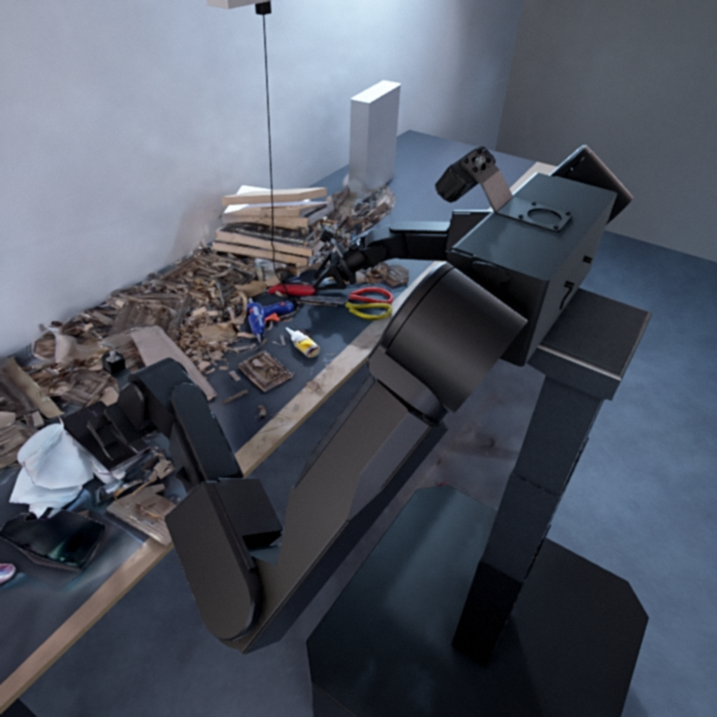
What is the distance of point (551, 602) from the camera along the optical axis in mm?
1308

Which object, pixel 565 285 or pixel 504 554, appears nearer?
pixel 565 285

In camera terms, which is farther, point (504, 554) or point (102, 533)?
point (504, 554)

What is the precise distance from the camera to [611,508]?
1804mm

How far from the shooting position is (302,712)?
1343 mm

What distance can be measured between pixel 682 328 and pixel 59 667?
2618mm

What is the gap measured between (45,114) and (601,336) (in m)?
1.068

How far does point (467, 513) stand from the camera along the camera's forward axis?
1.480 m

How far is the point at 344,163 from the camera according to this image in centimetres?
202.1

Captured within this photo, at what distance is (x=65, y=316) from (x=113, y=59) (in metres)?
0.557

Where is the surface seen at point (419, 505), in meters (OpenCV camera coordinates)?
(0.160, 0.386, 1.494)

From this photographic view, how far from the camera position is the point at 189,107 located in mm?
1363

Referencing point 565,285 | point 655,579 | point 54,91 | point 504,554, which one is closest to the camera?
point 565,285

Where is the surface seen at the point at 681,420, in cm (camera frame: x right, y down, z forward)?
(119.6, 23.0, 210.6)

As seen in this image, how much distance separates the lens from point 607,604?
4.295ft

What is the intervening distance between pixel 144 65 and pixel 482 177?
915 mm

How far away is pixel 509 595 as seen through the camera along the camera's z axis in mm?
1004

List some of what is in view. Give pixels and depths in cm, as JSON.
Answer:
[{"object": "black flat panel", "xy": [76, 540], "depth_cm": 86.9}, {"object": "crumpled white sheets", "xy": [46, 487], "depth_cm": 93.7}, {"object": "white box", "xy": [364, 119], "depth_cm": 166.6}]
